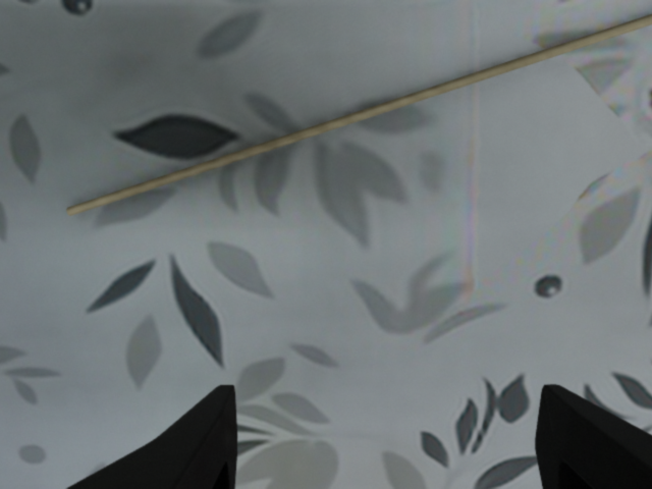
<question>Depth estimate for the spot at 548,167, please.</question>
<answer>about 264 mm</answer>
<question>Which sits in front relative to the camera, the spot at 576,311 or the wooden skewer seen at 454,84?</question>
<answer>the wooden skewer seen at 454,84</answer>
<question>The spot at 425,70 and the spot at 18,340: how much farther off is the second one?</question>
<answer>about 43 mm</answer>
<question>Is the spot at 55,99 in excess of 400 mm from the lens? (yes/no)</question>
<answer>no</answer>
